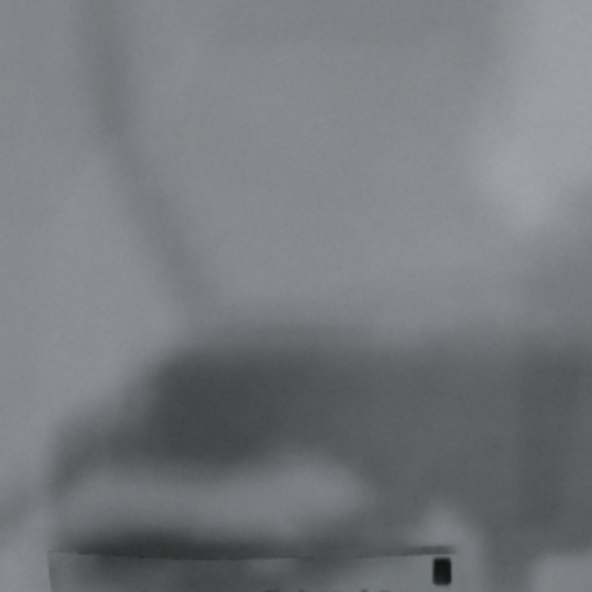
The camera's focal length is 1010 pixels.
Prompt: Tell me the distance between the spot at pixel (x=342, y=480) and the spot at pixel (x=160, y=358).
A) 0.6 inches B) 1.3 inches
Response: B

Prompt: How far away does the spot at pixel (x=485, y=380) sit from the point where this was shot?
A) 6.0 inches B) 1.4 inches C) 2.9 inches
Response: A

Prompt: What is the Euclidean distance between the spot at pixel (x=311, y=217) and the spot at pixel (x=307, y=589)?
A) 3.7 inches B) 2.1 inches C) 1.2 inches
Response: B

